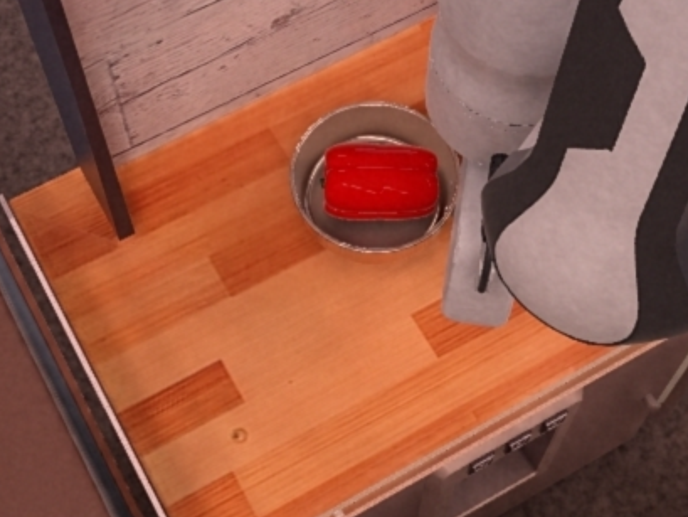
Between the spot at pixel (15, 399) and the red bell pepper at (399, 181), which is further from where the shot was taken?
I'd go with the red bell pepper at (399, 181).
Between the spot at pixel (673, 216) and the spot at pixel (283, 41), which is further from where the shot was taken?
I'd go with the spot at pixel (283, 41).
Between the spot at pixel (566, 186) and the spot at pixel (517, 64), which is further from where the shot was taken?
I'd go with the spot at pixel (517, 64).
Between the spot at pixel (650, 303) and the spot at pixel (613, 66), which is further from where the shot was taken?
I'd go with the spot at pixel (650, 303).
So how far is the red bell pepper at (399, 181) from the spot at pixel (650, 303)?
Somewhere around 286 mm.
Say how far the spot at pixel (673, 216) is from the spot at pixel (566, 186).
Best guess: 41 mm.
